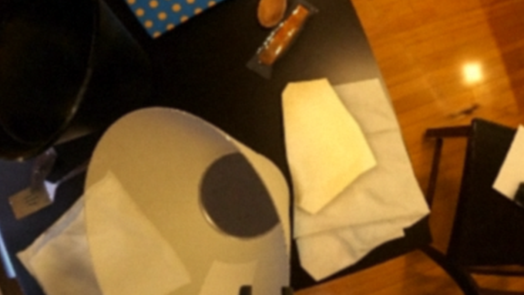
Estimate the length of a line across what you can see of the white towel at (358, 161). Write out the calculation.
Real span ≈ 19.5 cm
Opposite edges: (293, 185), (404, 145)
Apparent span = √((404 − 293)² + (185 − 145)²) = 118 px
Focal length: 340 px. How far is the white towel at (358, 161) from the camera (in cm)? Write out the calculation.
Distance = focal length × real span ÷ apparent span = 340 × 19.5 ÷ 118 = 56.2 cm
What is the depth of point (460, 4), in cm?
127.0
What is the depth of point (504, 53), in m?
1.250
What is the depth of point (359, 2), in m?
1.311
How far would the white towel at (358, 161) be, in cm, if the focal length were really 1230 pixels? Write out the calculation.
Distance = focal length × real span ÷ apparent span = 1230 × 19.5 ÷ 118 = 203.3 cm
